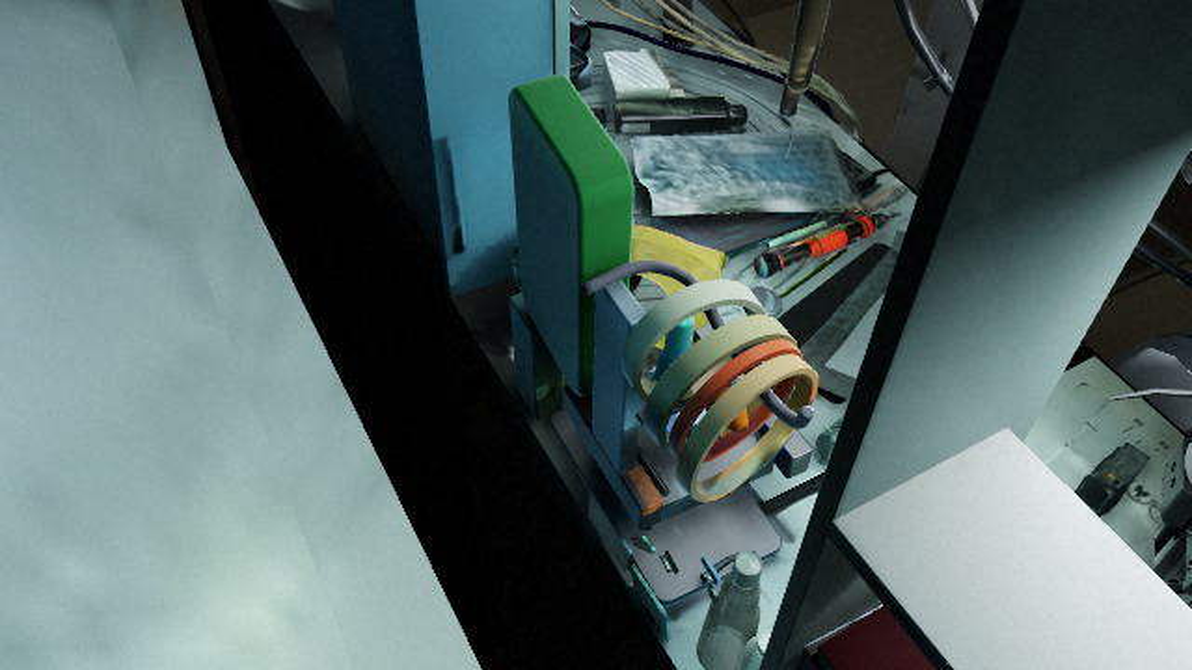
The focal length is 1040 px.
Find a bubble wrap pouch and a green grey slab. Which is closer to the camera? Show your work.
Bubble wrap pouch: pixel (812, 185), depth ≈ 77.3 cm
Green grey slab: pixel (565, 179), depth ≈ 45.4 cm
Depths: 45.4 < 77.3
Answer: green grey slab
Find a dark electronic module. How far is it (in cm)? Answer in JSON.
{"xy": [1105, 492], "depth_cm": 63.0}
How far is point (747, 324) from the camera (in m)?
0.449
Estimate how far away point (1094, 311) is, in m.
0.329
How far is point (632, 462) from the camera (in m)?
0.550
